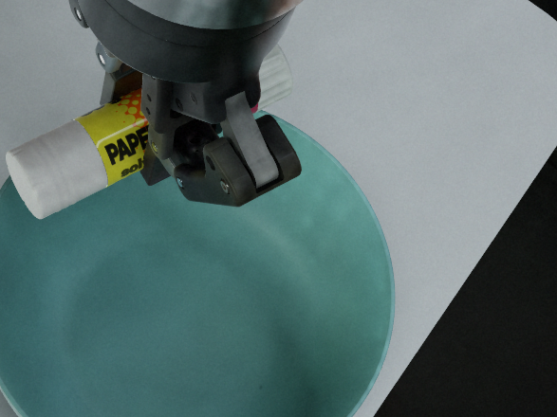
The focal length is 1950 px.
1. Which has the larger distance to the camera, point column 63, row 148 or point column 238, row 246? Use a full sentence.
Between point column 63, row 148 and point column 238, row 246, the object deeper in the scene is point column 238, row 246.
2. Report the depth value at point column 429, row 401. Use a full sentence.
The distance from the camera to point column 429, row 401 is 59.8 inches.
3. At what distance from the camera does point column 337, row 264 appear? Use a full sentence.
From where the picture was taken, point column 337, row 264 is about 33.1 inches away.
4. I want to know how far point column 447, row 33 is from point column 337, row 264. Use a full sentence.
As the crow flies, point column 447, row 33 to point column 337, row 264 is 5.7 inches.
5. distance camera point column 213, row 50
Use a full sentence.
The distance between the camera and point column 213, row 50 comes out to 24.3 inches.
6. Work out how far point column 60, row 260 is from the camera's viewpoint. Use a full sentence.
Point column 60, row 260 sits 33.2 inches from the camera.
